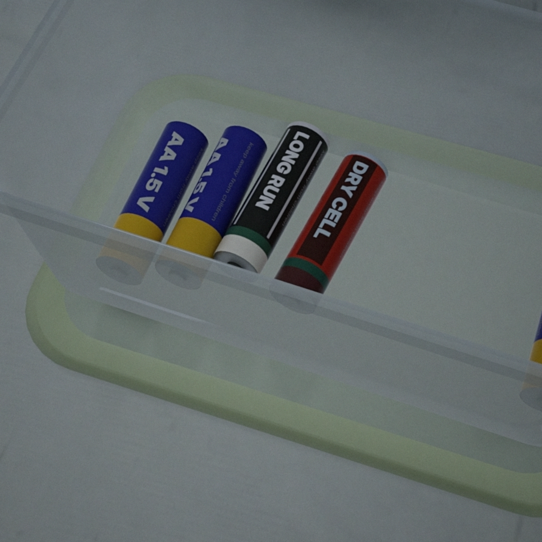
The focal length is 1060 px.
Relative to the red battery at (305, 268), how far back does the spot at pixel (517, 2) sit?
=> 7.2cm.
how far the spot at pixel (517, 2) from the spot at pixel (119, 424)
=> Roughly 19.5cm in a straight line.
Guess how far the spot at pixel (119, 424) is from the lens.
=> I'd say 28.4cm.
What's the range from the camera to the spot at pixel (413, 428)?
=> 28.1cm or so.
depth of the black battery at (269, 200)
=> It's roughly 29.7cm from the lens.
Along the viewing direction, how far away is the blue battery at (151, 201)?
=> Roughly 29.6cm from the viewpoint.
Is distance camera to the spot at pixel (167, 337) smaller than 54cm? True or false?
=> True
